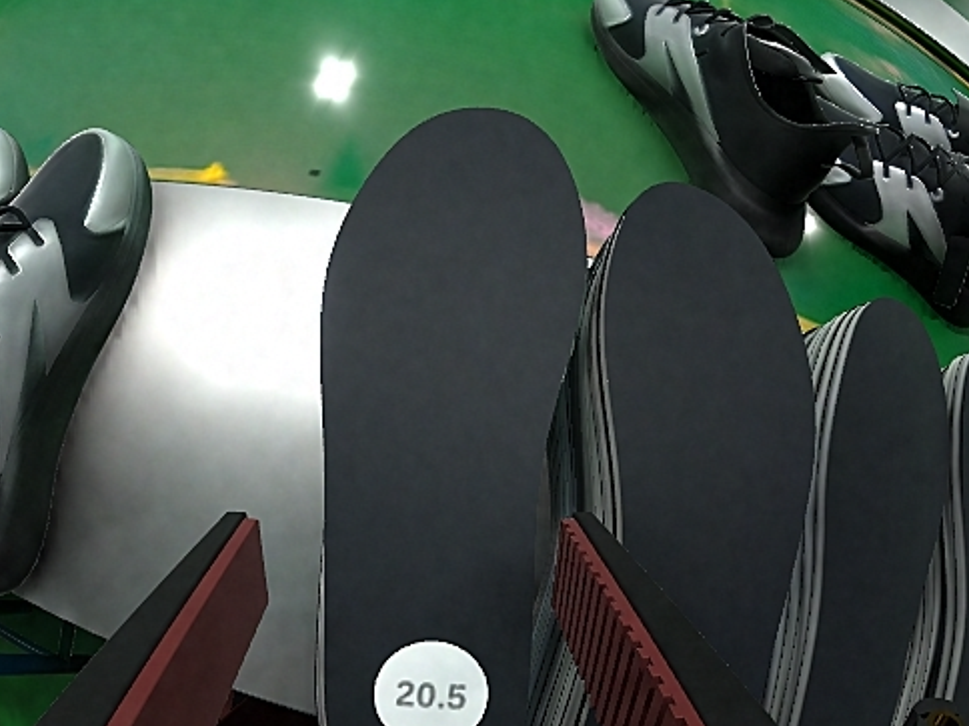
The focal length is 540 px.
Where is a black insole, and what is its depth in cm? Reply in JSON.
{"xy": [417, 687], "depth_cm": 12.9}
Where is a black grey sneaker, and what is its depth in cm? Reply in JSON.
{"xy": [757, 113], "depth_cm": 21.2}
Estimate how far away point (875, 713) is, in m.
0.135
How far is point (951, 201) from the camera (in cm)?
20.4
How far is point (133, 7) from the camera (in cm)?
33.1
